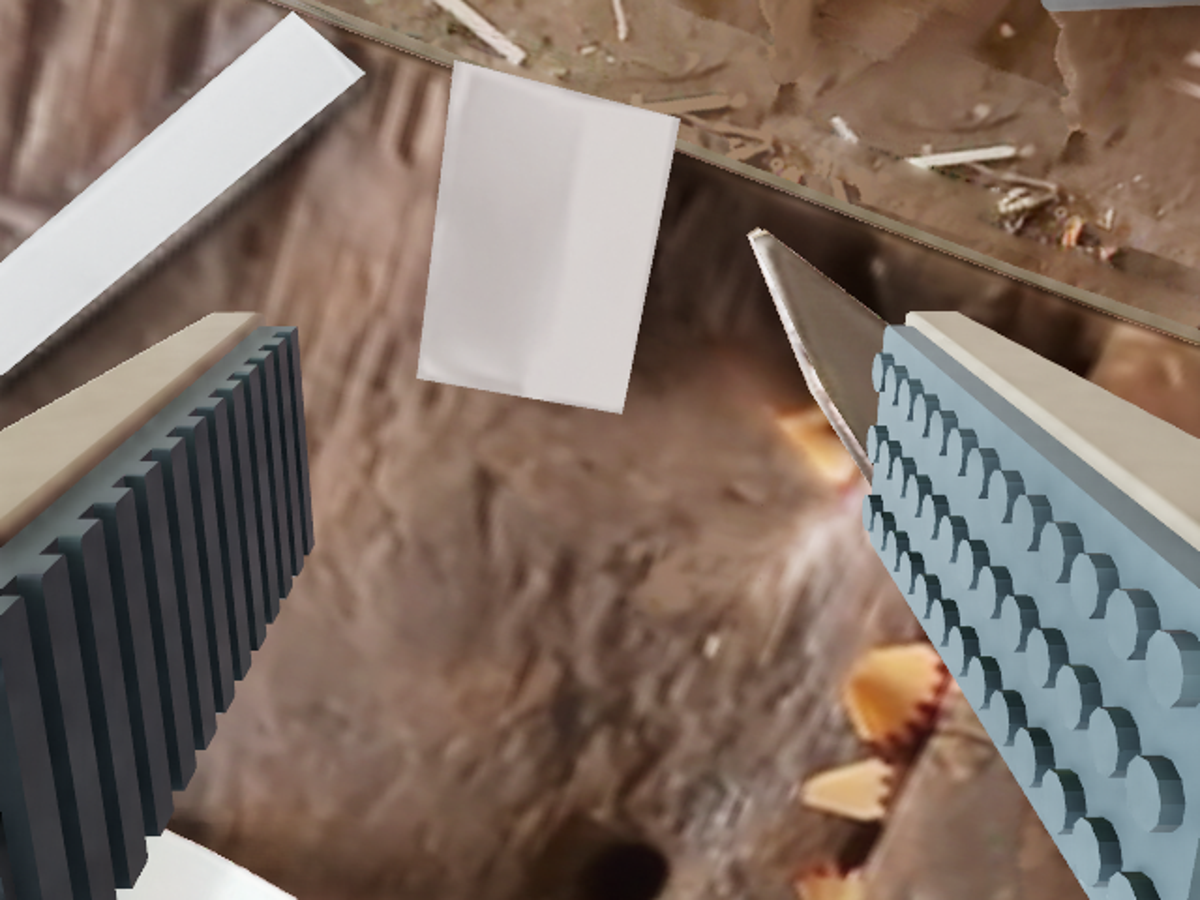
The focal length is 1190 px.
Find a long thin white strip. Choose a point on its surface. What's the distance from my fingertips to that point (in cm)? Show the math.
Where the fingertips would meet: pixel (587, 428), depth: about 10.1 cm
Long thin white strip: pixel (278, 81), depth: about 14.7 cm
Forward = object depth - fingertip depth = 14.7 - 10.1 = 4.6 cm
Right of the fingertips: about -3.9 cm
Down from the fingertips: about -4.4 cm
Straight-line distance = sqrt(forward^2 + right^2 + down^2) = sqrt(4.6^2 + (-3.9)^2 + (-4.4)^2) = 7.5 cm
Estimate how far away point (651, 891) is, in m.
0.189
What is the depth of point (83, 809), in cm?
5.3
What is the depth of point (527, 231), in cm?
15.0
